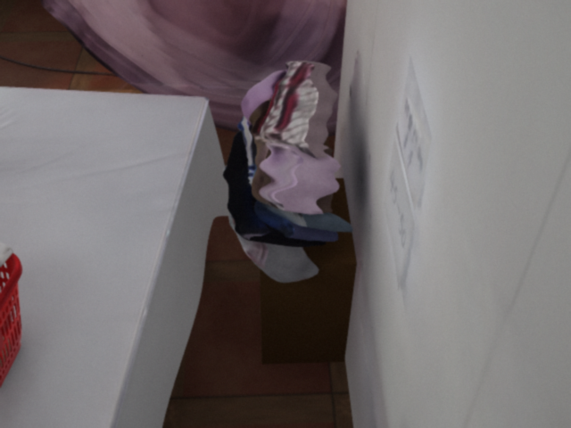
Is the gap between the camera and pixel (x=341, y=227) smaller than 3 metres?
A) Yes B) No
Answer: A
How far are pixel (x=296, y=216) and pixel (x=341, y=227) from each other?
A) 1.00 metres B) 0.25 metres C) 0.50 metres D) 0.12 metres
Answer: D
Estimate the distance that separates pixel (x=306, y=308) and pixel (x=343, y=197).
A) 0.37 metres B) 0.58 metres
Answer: A
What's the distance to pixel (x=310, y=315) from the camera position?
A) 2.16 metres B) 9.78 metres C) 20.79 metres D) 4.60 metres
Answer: A
